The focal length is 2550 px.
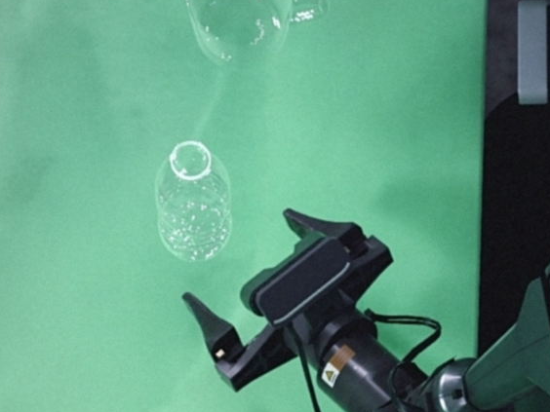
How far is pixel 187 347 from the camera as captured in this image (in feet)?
6.81

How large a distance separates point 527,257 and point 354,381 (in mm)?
827

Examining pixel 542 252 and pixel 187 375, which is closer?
pixel 187 375

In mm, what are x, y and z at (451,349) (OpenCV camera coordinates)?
(144, 117, 2076)

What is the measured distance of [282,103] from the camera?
215.1 centimetres

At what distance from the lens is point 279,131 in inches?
84.35

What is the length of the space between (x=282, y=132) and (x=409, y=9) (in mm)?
158

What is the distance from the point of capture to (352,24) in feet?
7.14

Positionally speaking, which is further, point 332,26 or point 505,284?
point 505,284

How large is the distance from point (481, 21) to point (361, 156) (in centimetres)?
16.2

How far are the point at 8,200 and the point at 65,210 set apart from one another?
4.9 cm

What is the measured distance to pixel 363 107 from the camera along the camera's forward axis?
84.66 inches

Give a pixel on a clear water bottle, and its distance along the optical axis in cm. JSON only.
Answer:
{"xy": [206, 182], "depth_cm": 196.8}

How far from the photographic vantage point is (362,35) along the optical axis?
217.4 cm

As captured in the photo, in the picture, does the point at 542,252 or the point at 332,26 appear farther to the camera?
the point at 542,252

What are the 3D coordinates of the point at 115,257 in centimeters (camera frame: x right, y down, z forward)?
(-13.2, 4.3, 210.2)

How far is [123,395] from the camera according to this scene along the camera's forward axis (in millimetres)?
2061

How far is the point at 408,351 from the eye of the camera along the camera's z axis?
2.08 metres
